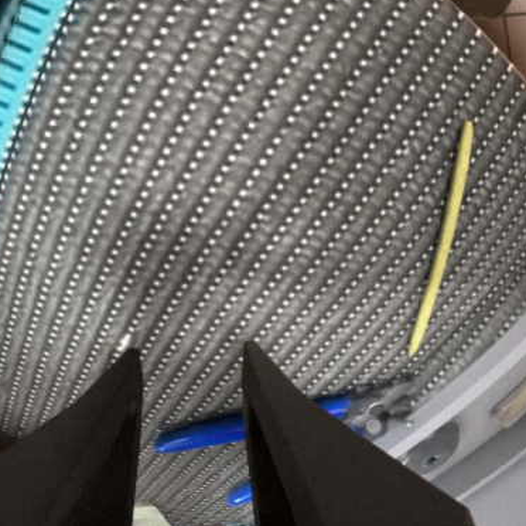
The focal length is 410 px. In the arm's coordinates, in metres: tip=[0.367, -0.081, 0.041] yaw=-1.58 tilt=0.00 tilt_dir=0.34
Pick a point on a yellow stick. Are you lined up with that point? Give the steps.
Yellow stick: at (451, 217)
Spot straight below the gripper: (193, 279)
Offset right in the image ~ 0.095 m
Offset up in the image ~ 0.029 m
Image right, in the arm's axes = (cos(yaw), sin(yaw)) = (cos(-1.58), sin(-1.58)) = (-0.009, -1.000)
Image up, in the arm's axes = (-sin(yaw), cos(yaw)) = (1.000, -0.009)
Move = offset right * image right + offset up * image up = 0.095 * (-0.009, -1.000) + 0.029 * (1.000, -0.009) = (0.028, -0.095) m
New position = tip + move = (0.367, -0.081) + (0.028, -0.095) = (0.395, -0.176) m
Length of the move = sqrt(0.028**2 + (-0.095)**2) = 0.099 m
Lined up (within 0.02 m)? 0.099 >= 0.02, so no
